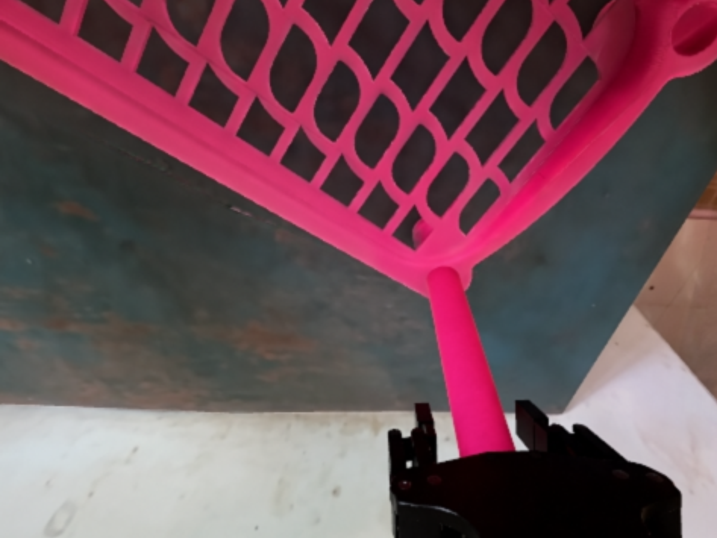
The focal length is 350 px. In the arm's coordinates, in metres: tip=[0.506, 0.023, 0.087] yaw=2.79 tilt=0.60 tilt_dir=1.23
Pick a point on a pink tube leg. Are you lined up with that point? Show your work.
Pink tube leg: pixel (452, 314)
Spot straight below the gripper: (432, 249)
Offset right in the picture ≈ -0.001 m
Offset up in the picture ≈ 0.012 m (measured parallel to the ground, though from here the point appears below the landing spot)
Picture right, in the arm's axes = (cos(yaw), sin(yaw)) = (cos(2.79), sin(2.79)) = (-0.939, 0.344)
Picture up, in the arm's axes = (-sin(yaw), cos(yaw)) = (-0.344, -0.939)
Move = offset right · picture right + offset up · picture up = -0.001 · (-0.939, 0.344) + 0.012 · (-0.344, -0.939) = (-0.003, -0.012) m
New position = tip + move = (0.506, 0.023) + (-0.003, -0.012) = (0.503, 0.011) m
Length of the move = √((-0.003)² + (-0.012)²) = 0.012 m
Lined up (within 0.02 m)? 0.012 < 0.02, so yes
